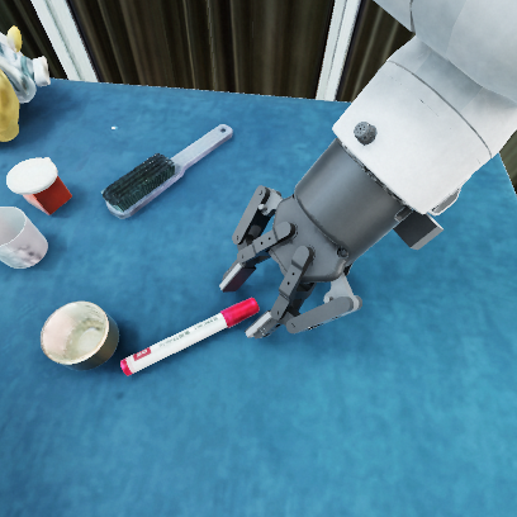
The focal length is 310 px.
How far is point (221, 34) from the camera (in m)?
0.690
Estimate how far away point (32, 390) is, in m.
0.295
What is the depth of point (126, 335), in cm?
32.0
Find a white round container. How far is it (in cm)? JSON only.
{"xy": [0, 224], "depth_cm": 34.8}
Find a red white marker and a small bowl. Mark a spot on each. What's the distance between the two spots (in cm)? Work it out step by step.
Red white marker: pixel (161, 347), depth ≈ 29.7 cm
Small bowl: pixel (85, 328), depth ≈ 31.6 cm
Difference in the image plane ≈ 8.3 cm
Depth difference = 31.6 - 29.7 = 1.9 cm
Total distance = √(difference in the image plane² + depth difference²) = √(8.3² + 1.9²) = 8.5 cm
